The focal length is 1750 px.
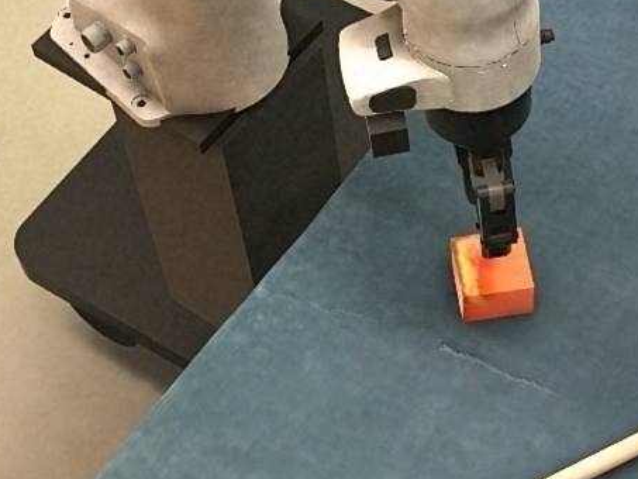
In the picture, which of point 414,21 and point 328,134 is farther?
point 328,134

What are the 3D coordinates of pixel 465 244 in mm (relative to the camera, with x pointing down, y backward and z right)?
(4, -1386, 116)

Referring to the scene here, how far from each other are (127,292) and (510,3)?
1.125 m

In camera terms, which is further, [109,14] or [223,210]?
[223,210]

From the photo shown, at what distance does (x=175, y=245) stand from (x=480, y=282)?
474 millimetres

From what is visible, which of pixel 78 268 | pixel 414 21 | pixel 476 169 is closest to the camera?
pixel 414 21

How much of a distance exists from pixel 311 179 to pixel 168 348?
461mm

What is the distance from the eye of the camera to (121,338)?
222.0 cm

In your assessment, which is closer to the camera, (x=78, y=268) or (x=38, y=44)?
(x=38, y=44)

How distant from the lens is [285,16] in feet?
5.174

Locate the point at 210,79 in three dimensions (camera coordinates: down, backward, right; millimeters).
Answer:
(-136, -1498, -93)

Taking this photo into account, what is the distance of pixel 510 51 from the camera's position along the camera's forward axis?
110.6 centimetres

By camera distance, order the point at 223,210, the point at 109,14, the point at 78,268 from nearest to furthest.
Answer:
the point at 109,14
the point at 223,210
the point at 78,268

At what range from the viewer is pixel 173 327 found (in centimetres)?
208.4

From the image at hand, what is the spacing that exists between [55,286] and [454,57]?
3.720 ft

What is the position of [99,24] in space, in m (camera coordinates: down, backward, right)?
(-0.186, -1.522, -0.190)

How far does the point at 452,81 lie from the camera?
1122 millimetres

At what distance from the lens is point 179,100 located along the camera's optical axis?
1.511m

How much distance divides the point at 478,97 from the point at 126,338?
1154 mm

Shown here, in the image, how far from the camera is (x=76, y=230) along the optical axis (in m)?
2.182

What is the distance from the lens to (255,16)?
1.485 meters

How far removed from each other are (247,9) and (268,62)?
68 mm

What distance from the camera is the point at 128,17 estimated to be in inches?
58.25
